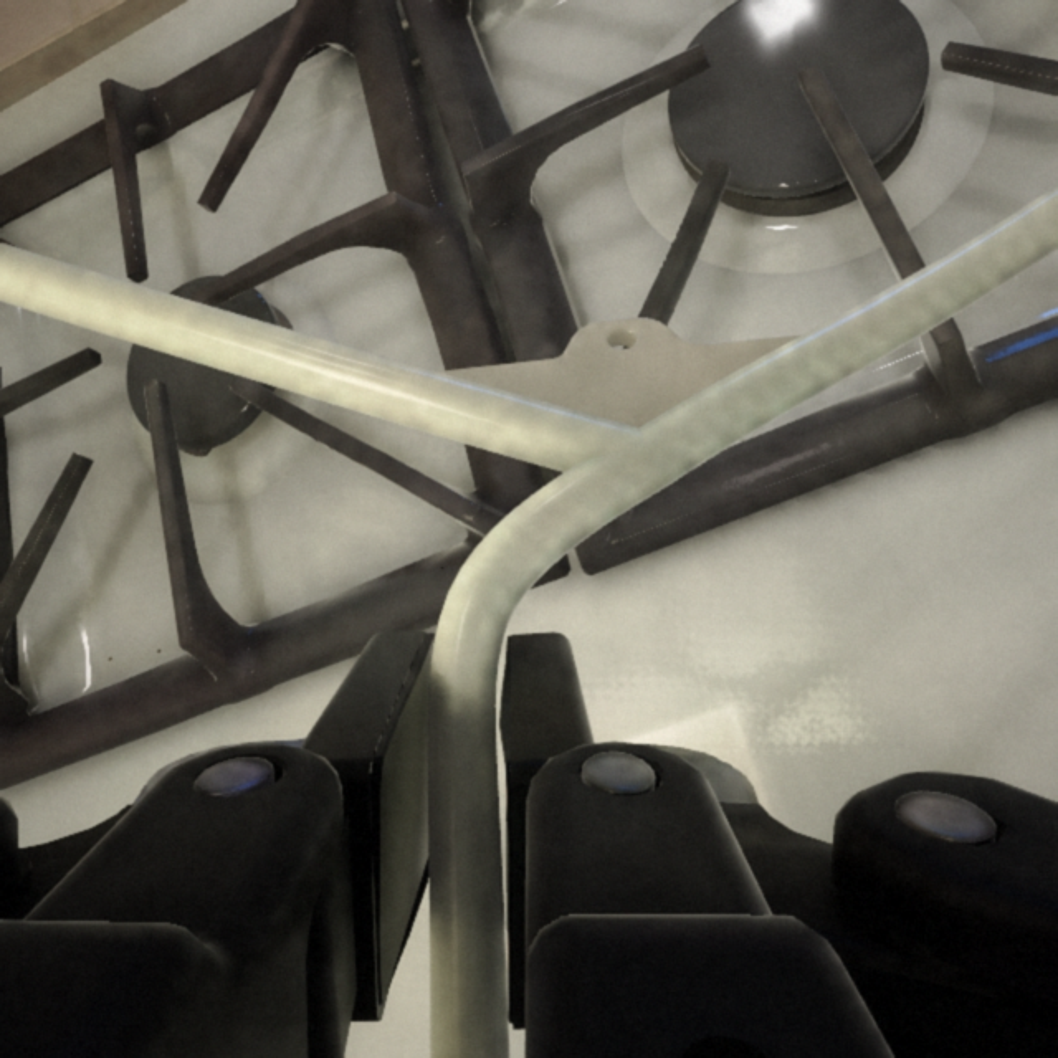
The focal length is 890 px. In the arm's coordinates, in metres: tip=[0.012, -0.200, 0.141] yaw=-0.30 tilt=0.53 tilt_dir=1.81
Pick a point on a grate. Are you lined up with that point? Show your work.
Grate: at (179, 695)
Going straight down, the gripper lands at: (667, 764)
Error right in the picture ≈ -0.156 m
Error up in the picture ≈ 0.023 m
Picture right, in the arm's axes = (cos(yaw), sin(yaw)) = (cos(-0.30), sin(-0.30)) = (0.955, -0.296)
Picture up, in the arm's axes = (-sin(yaw), cos(yaw)) = (0.296, 0.955)
Move = error right × picture right + error up × picture up = -0.156 × (0.955, -0.296) + 0.023 × (0.296, 0.955) = (-0.142, 0.068) m
Target = tip + move = (0.012, -0.200) + (-0.142, 0.068) = (-0.130, -0.132) m
Length of the move = √((-0.142)² + 0.068²) = 0.157 m
Lined up (within 0.02 m)? 0.157 ≥ 0.02, so no
